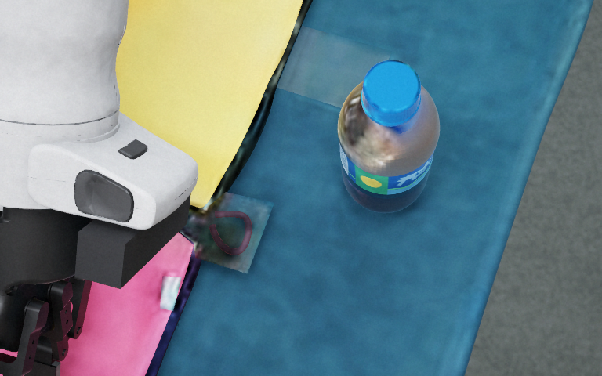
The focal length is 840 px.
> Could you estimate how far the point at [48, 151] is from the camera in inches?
16.1 inches
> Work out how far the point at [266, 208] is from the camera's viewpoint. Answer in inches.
23.1 inches
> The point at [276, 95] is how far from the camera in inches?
24.3 inches
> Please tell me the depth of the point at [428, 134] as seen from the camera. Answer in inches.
18.5 inches
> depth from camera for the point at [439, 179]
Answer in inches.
23.2 inches
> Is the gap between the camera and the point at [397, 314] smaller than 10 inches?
no
